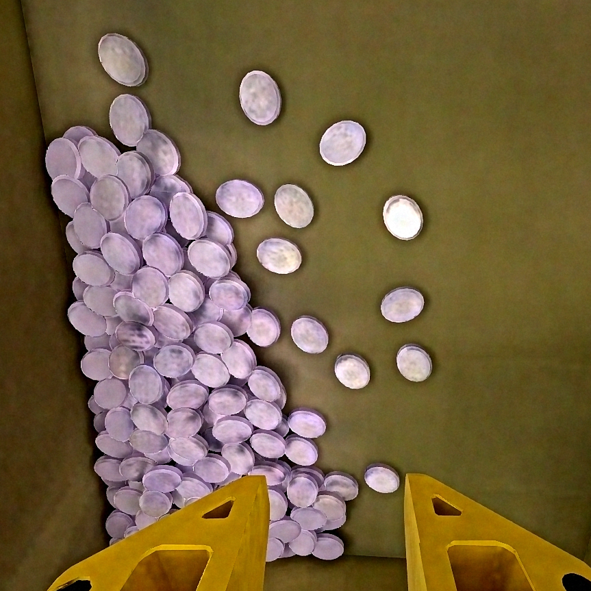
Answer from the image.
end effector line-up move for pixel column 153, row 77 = left 47 mm; up 75 mm
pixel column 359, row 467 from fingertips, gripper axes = right 6 mm; down 44 mm; forward 38 mm
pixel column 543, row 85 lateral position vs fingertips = right 50 mm
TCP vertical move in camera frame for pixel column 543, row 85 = up
